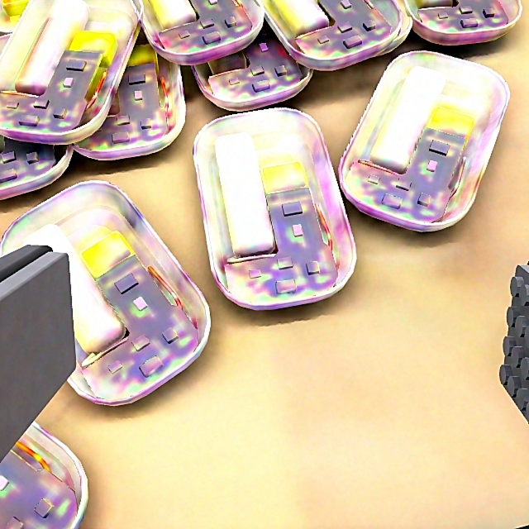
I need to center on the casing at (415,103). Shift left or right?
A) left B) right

B

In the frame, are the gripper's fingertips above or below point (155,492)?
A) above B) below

A

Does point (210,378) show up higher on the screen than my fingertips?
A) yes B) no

B

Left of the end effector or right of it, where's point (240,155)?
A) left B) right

A

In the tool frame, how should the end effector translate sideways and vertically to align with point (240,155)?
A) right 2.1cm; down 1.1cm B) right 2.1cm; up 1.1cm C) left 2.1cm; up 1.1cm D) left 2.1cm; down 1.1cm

C

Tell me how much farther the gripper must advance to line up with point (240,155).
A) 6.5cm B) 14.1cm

B

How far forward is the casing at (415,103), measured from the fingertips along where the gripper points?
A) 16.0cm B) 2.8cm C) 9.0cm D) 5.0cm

A

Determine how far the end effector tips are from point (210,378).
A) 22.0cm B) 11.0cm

B

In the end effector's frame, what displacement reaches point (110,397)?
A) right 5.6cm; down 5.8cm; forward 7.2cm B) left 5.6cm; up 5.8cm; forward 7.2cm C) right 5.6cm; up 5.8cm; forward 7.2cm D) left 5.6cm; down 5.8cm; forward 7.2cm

D

